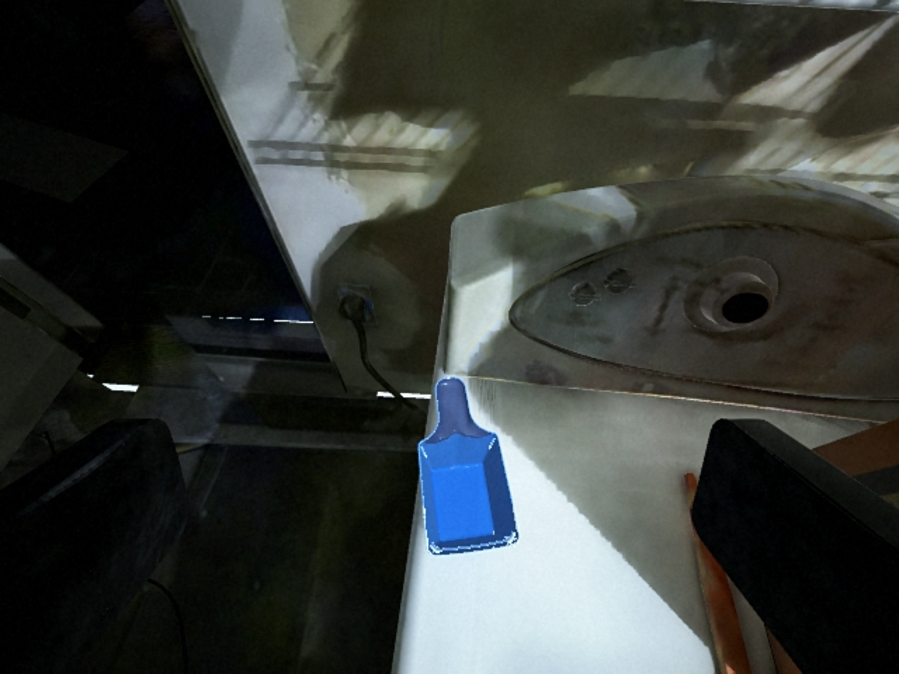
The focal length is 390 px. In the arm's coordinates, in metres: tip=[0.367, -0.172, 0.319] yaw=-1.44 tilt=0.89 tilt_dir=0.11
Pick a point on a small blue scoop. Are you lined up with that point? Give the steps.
Small blue scoop: at (474, 525)
Going straight down, the gripper lands at: (435, 538)
Offset right in the picture ~ 0.030 m
Offset up in the picture ~ 0.010 m
Picture right, in the arm's axes = (cos(yaw), sin(yaw)) = (cos(-1.44), sin(-1.44)) = (0.130, -0.991)
Picture up, in the arm's axes = (-sin(yaw), cos(yaw)) = (0.991, 0.130)
Move = offset right * picture right + offset up * picture up = 0.030 * (0.130, -0.991) + 0.010 * (0.991, 0.130) = (0.014, -0.028) m
New position = tip + move = (0.367, -0.172) + (0.014, -0.028) = (0.381, -0.200) m
Distance to move = sqrt(0.014**2 + (-0.028)**2) = 0.031 m
Lined up (within 0.02 m)? 0.031 >= 0.02, so no
